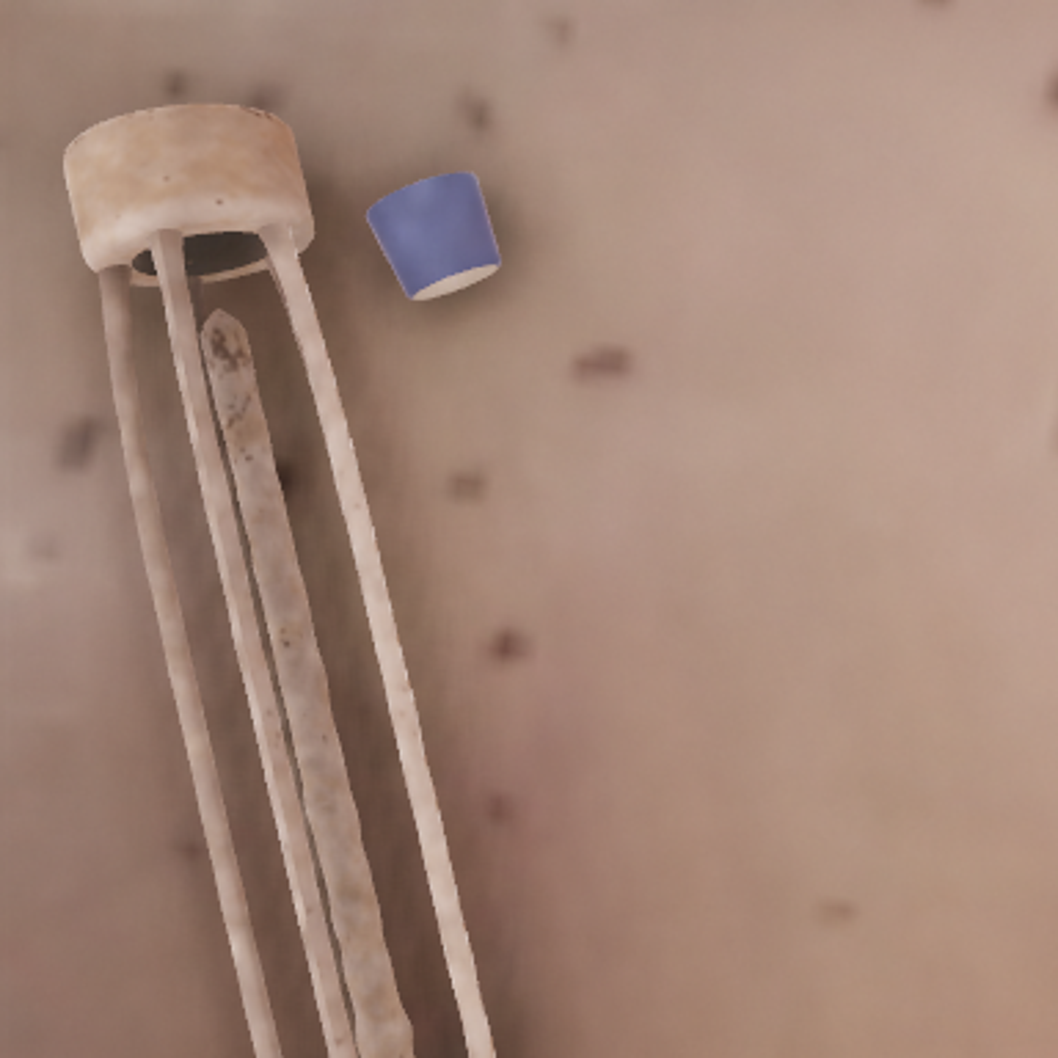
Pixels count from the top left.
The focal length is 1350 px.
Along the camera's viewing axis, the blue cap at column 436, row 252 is 0.219 meters out.
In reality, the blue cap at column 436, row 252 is 0.018 meters wide.
